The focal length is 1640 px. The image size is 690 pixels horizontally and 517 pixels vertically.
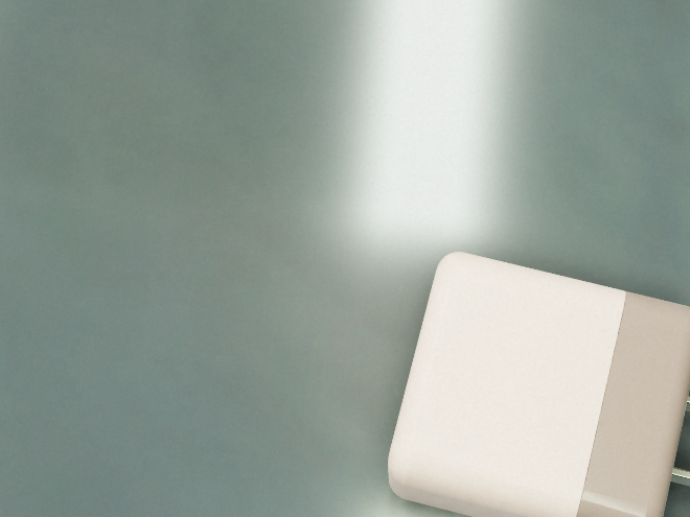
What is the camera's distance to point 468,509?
0.913ft

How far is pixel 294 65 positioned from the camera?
0.318 metres

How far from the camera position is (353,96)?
0.315m

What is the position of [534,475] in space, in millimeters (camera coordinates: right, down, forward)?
(31, 35, 266)

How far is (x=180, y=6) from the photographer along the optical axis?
1.057 feet

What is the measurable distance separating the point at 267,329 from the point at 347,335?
1.5cm

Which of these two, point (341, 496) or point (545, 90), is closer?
point (341, 496)

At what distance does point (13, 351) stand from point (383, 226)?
73 millimetres

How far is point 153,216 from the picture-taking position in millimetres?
310

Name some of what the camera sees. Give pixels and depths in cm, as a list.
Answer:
- white charger (544,371): 27.1 cm

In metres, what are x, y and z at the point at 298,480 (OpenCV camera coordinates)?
(-0.008, 0.040, 0.295)

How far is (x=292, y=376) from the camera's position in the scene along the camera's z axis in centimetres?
30.0

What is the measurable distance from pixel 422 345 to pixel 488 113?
0.059 m

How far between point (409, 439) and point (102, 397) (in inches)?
2.50

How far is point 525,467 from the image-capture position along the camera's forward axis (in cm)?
26.7

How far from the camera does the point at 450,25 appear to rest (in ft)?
1.046

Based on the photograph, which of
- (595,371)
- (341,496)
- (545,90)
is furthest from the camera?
(545,90)

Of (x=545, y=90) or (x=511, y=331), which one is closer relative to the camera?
(x=511, y=331)
